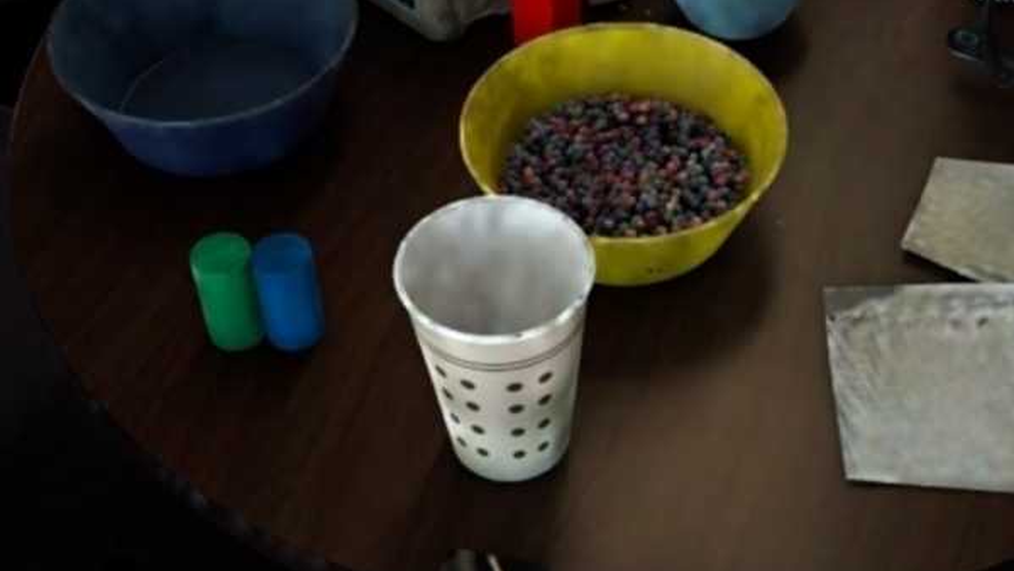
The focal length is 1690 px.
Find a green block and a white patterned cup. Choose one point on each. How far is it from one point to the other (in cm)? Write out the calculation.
Green block: at (241, 326), depth ≈ 86.3 cm
White patterned cup: at (476, 268), depth ≈ 80.6 cm
Offset across the image ≈ 12.9 cm
Depth offset = 86.3 - 80.6 = 5.7 cm
Straight-line distance = √(offset across the image² + depth offset²) = √(12.9² + 5.7²) = 14.1 cm
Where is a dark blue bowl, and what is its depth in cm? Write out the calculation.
Pixel: (143, 56)
Opposite edges: (47, 54), (344, 54)
Span in pixels = 344 - 47 = 297 px
Physical span ≈ 16.4 cm
Depth = focal length · physical span / span in pixels = 1690 · 16.4 / 297 = 93.3 cm
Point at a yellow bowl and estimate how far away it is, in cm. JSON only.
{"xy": [603, 49], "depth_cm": 96.6}
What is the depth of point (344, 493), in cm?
81.6
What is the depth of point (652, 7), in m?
1.079
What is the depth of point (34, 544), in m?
1.808
